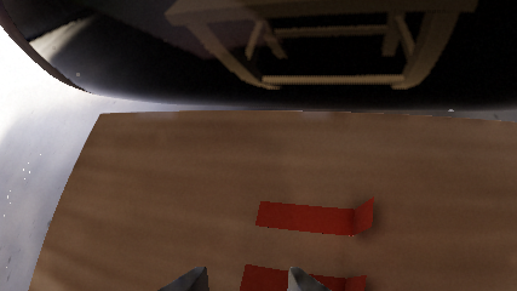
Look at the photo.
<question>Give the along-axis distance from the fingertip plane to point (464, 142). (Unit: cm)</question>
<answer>9.1</answer>
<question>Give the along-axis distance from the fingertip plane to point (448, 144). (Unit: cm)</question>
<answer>9.4</answer>
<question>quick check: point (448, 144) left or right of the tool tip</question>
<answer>right</answer>
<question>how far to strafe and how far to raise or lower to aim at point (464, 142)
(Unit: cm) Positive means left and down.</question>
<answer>[-13.9, -2.5]</answer>
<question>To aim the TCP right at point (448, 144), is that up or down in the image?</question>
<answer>up</answer>
